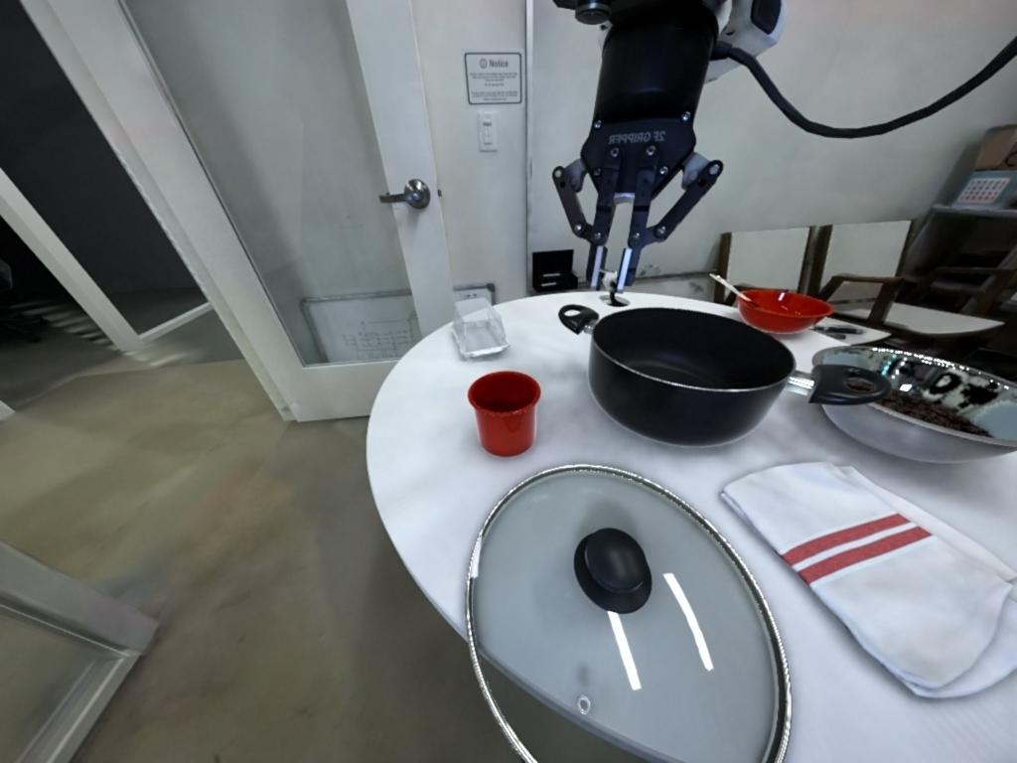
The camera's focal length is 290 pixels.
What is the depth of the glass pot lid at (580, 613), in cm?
22.7
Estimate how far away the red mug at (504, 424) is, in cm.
38.4
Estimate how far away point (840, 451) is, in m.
0.369
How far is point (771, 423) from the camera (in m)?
0.414
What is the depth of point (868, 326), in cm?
134.0
